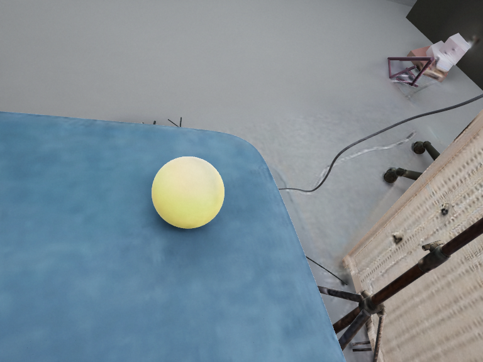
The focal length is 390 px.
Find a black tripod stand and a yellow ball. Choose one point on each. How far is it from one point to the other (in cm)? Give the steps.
Black tripod stand: at (437, 248), depth ≈ 64.0 cm
Yellow ball: at (192, 193), depth ≈ 31.0 cm
Difference in the image plane ≈ 37.5 cm
Depth difference = 64.0 - 31.0 = 33.0 cm
Total distance = √(difference in the image plane² + depth difference²) = √(37.5² + 33.0²) = 50.0 cm
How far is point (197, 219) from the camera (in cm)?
32.0
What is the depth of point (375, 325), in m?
1.170
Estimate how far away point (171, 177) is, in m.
0.314
